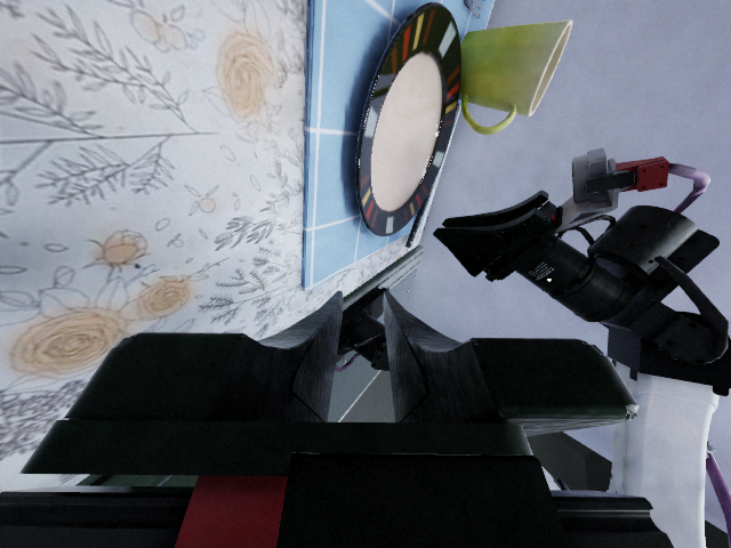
camera range to the yellow green mug at x=508, y=72:
10.4 inches.
depth at the beige plate at x=420, y=57:
9.0 inches.
estimated depth of the spot at pixel x=432, y=333:
3.3 inches.
